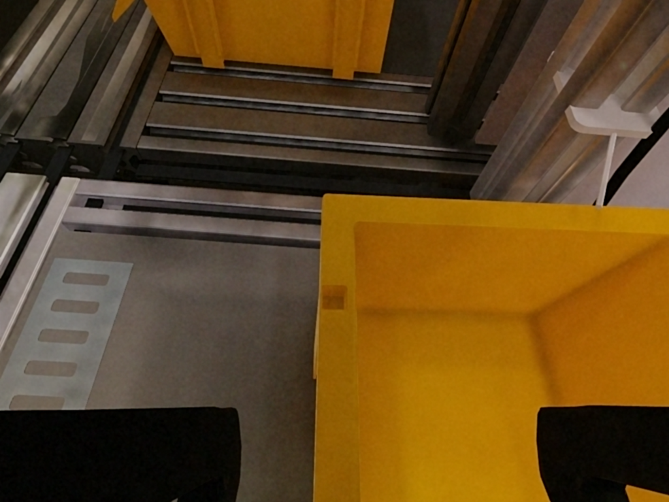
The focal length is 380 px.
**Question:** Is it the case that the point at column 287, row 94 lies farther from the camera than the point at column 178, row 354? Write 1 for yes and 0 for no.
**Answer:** 1

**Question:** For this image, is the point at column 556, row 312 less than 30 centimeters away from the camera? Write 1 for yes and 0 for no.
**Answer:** 1

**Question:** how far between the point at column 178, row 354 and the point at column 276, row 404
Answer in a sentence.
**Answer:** They're about 4.9 centimeters apart.

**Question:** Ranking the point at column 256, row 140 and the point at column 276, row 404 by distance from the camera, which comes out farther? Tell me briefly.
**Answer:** The point at column 256, row 140, I'd say.

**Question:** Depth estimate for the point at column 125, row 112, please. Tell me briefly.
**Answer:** Close to 24.7 centimeters.

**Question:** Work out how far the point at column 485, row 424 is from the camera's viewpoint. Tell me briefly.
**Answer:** 16.0 centimeters.

